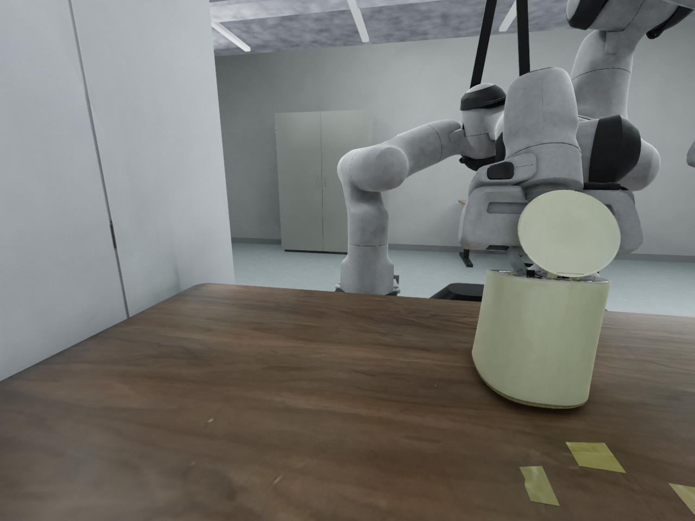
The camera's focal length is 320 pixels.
The estimated depth of the cream colored bin at (x=543, y=341) from the camera is 0.357 m.
The estimated depth of point (x=183, y=141) from the camera is 0.758 m.
The estimated depth of point (x=226, y=382) from the camera is 0.430 m.
The estimated depth of point (x=65, y=356) from the camera is 0.492 m.
The estimated depth of point (x=96, y=502) from the camera is 0.272 m.
The estimated depth of point (x=661, y=461) from the camera is 0.313 m.
Judging by eye, point (x=638, y=464) is 0.309 m from the camera.
